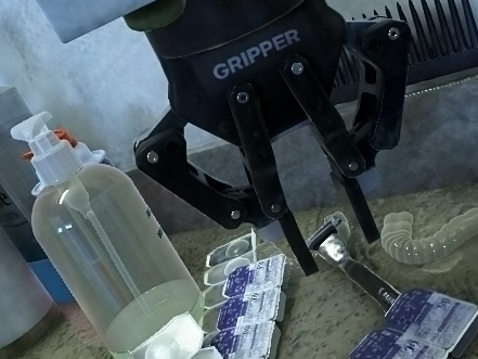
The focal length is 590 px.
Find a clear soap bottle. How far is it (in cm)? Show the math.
Location: (92, 212)
Edges: (68, 288), (161, 228)
Size in the image = sqrt((161 - 68)^2 + (288 - 228)^2) = 111 px
Real size ≈ 7.2 cm
Depth = focal length * real size / size in the image = 590 * 7.2 / 111 = 38.3 cm
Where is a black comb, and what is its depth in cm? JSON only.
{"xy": [466, 52], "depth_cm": 37.8}
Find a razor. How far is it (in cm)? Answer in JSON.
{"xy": [376, 286], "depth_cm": 33.9}
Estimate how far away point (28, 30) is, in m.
0.558
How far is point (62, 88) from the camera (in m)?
0.577
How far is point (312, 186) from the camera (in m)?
0.477
